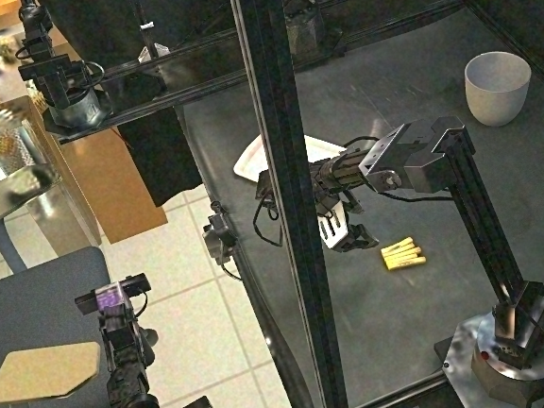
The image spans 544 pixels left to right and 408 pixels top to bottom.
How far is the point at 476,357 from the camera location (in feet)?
3.361

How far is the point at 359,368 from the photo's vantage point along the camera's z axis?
3.724 feet

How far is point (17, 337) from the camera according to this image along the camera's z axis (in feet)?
5.516

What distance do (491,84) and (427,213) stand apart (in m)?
0.343

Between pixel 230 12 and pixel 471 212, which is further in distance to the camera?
pixel 230 12

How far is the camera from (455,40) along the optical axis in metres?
1.629

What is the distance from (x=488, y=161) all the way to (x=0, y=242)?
1.166m

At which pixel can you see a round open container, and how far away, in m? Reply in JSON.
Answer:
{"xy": [504, 87], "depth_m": 1.454}

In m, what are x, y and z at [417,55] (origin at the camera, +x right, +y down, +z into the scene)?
(0.330, -0.337, 1.615)

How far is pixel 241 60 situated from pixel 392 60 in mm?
357

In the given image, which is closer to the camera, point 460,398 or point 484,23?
point 460,398

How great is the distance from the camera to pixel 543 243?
123.2cm

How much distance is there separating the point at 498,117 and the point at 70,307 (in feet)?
3.466

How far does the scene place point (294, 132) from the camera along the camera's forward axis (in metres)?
0.382

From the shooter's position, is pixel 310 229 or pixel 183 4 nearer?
pixel 310 229

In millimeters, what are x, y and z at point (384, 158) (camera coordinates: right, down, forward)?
(139, -56, 878)

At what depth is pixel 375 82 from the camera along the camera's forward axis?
1.577 metres

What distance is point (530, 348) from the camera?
3.184 feet
